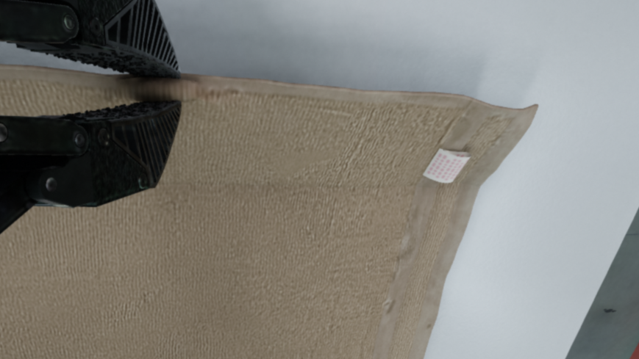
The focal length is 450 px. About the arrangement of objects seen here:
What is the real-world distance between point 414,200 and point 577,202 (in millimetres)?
153

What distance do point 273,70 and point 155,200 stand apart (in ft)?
0.349

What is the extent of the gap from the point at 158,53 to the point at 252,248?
0.171 meters

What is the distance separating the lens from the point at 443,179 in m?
0.301

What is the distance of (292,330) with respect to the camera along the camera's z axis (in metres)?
0.347

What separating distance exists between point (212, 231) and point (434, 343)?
0.786 ft

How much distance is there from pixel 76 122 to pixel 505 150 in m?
0.253

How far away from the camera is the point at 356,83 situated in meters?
0.276

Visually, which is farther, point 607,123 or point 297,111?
point 607,123

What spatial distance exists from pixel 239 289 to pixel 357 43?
18.6 centimetres

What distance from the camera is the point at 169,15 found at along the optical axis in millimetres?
235

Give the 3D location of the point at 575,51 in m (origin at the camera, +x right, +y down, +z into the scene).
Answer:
(0.172, -0.086, 0.300)

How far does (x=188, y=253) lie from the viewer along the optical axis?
0.299m

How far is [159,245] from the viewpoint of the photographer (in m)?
0.291

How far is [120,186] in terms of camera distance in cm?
14.0

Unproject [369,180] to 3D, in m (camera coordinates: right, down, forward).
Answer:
(0.033, 0.001, 0.298)

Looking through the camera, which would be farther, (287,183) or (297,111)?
(287,183)

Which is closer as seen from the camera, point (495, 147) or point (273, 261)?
point (495, 147)

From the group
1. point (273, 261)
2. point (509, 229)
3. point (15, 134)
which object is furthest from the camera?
point (509, 229)

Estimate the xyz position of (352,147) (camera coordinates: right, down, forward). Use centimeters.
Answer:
(2.0, -1.9, 27.1)

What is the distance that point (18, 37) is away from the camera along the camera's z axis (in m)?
0.099

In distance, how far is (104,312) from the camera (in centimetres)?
30.6

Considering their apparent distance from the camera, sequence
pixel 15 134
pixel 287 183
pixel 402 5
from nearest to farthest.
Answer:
pixel 15 134 → pixel 402 5 → pixel 287 183
